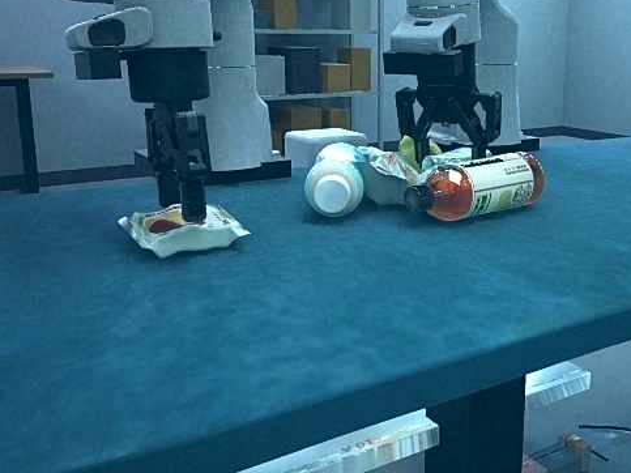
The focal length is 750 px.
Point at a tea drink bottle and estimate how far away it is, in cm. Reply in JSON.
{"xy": [450, 180], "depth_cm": 83.0}
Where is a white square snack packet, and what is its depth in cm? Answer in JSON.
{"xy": [221, 231], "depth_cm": 73.4}
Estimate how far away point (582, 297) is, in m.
0.622
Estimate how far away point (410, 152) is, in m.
1.022
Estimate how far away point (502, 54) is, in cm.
129.0
